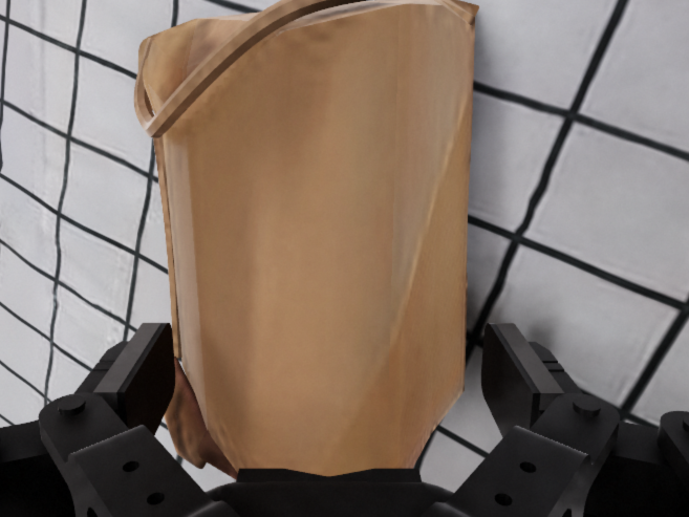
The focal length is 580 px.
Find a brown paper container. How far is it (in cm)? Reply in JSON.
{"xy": [320, 338], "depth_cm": 13.3}
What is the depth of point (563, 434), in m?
0.105
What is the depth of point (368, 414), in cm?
13.5
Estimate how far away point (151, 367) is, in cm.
13.9
